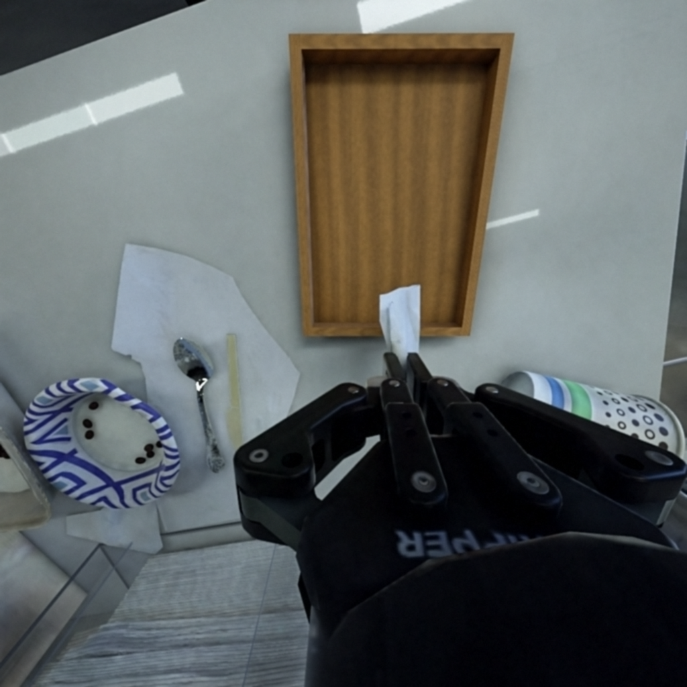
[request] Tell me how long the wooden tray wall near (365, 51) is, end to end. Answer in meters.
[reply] 0.134 meters.
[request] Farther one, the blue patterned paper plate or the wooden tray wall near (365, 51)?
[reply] The blue patterned paper plate.
